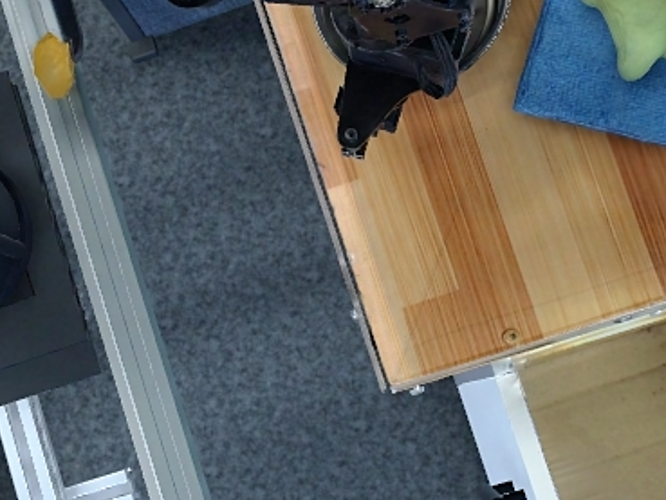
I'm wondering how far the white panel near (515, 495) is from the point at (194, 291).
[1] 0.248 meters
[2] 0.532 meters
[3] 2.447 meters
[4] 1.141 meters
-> 2
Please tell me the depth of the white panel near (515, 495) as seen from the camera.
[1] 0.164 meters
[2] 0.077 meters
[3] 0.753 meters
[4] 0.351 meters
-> 3
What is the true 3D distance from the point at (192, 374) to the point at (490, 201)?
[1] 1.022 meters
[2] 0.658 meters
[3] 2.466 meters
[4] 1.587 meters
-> 2
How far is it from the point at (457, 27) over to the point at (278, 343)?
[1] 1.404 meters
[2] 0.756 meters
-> 2
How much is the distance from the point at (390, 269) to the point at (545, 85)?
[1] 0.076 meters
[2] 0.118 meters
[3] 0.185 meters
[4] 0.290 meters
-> 2
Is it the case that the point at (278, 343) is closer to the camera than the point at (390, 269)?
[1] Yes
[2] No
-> 2
